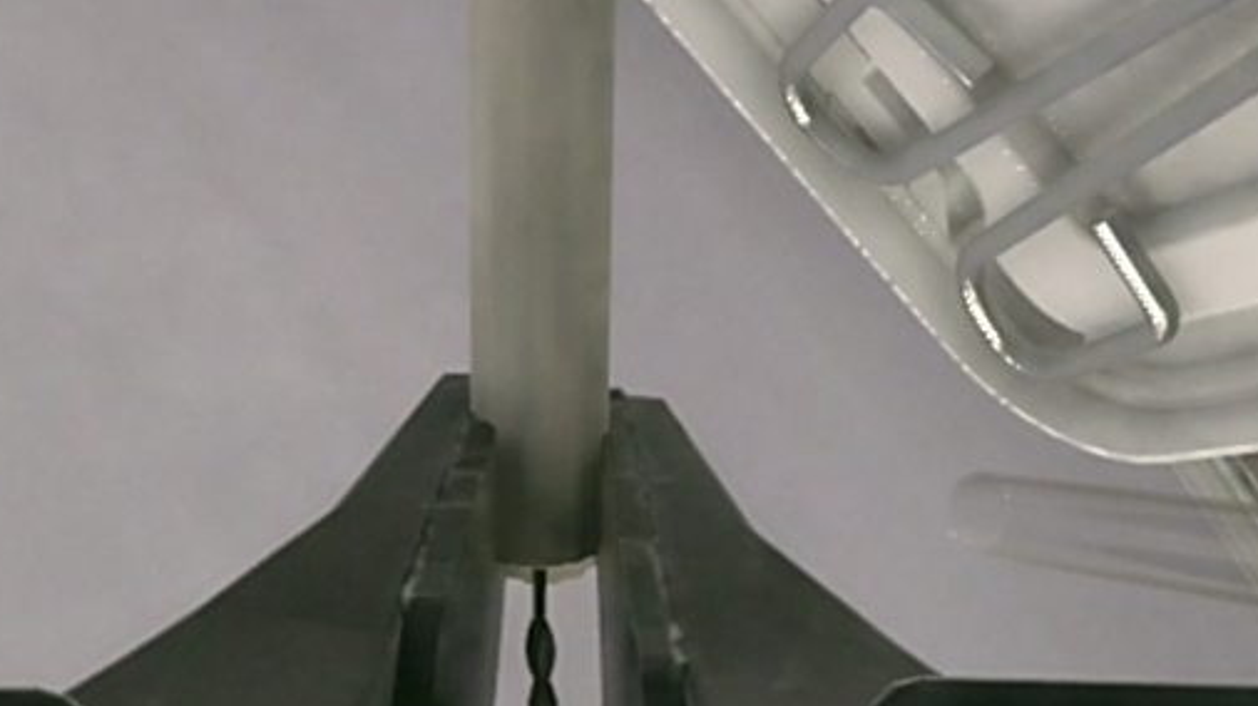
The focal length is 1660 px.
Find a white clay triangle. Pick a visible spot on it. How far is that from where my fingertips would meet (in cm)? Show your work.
Where the fingertips would meet: at (547, 364), depth ≈ 14.4 cm
White clay triangle: at (550, 78), depth ≈ 11.8 cm
Ahead = object depth − fingertip depth = 11.8 − 14.4 = -2.6 cm
Right of the fingertips ≈ 0.1 cm
Down from the fingertips ≈ -1.7 cm
Total distance = √(ahead² + right² + down²) = √((-2.6)² + 0.1² + (-1.7)²) = 3.1 cm
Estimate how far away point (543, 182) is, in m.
0.12
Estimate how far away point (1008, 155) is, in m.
0.25
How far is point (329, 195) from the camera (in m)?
0.32
